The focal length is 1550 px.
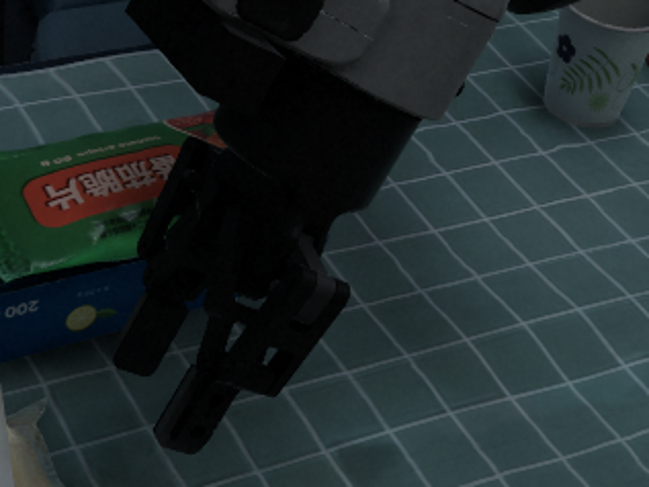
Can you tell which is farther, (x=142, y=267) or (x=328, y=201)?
(x=142, y=267)

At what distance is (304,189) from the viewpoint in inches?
23.99

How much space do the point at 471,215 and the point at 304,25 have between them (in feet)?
1.276

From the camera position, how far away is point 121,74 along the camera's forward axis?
3.299 feet

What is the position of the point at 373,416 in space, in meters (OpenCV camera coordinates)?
(0.025, 0.089, 0.793)

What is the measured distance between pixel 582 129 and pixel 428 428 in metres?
0.324

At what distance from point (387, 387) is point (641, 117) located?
1.159ft

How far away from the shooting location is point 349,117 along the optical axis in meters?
0.602

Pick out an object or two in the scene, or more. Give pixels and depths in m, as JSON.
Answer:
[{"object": "white paper cup", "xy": [594, 86], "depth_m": 1.023}]

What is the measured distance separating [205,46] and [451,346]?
1.067 ft

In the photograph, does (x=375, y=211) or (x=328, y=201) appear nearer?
(x=328, y=201)

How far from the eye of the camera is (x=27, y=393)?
0.767 metres

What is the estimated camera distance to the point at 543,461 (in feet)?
2.587

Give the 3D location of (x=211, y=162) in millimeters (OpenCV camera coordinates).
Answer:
(-50, -36, 688)

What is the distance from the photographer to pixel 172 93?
0.998m

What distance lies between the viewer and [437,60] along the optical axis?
59.8cm

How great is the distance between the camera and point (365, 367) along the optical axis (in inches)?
32.26

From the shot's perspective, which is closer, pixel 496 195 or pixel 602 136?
pixel 496 195
